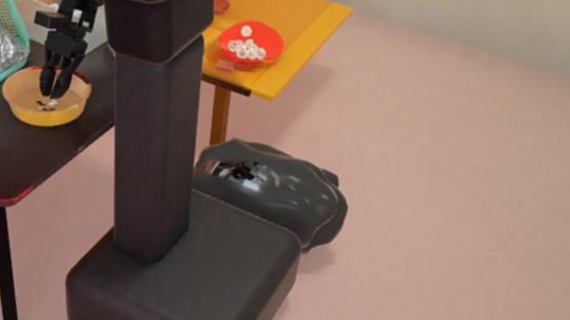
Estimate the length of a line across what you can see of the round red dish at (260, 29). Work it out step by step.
Physical size: about 22.2 cm
Opposite edges: (217, 43), (283, 43)
Apparent size = 283 - 217 = 66 px
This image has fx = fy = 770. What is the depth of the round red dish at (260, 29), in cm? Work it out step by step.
Distance from the camera = focal length * physical size / apparent size = 770 * 22.2 / 66 = 259.0 cm
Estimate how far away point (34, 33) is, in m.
2.07
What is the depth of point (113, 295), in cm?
181.2
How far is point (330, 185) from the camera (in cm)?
221.4
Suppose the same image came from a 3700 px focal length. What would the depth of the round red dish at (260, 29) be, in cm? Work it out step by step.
Distance from the camera = focal length * physical size / apparent size = 3700 * 22.2 / 66 = 1244.5 cm
